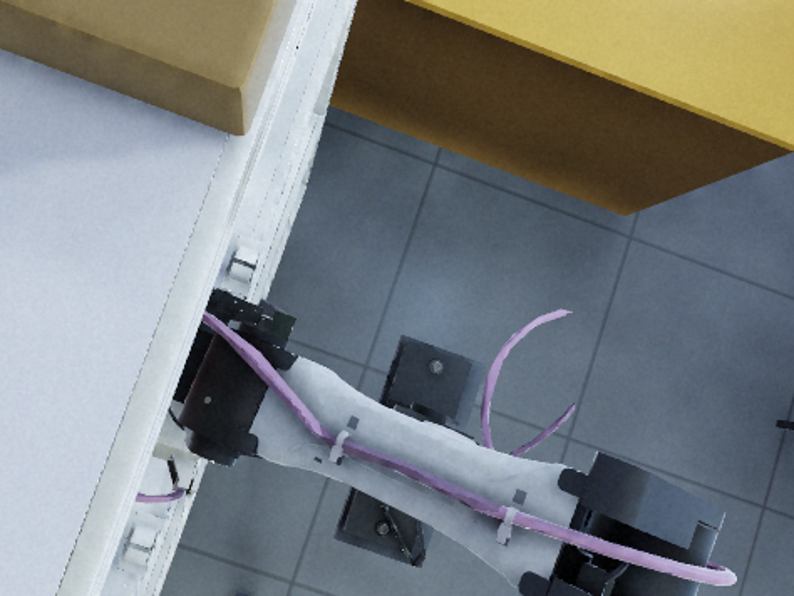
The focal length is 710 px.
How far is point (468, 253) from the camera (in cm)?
211.4
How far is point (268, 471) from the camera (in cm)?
201.1
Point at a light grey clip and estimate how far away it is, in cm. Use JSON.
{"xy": [136, 563], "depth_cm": 72.2}
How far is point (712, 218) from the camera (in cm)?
219.4
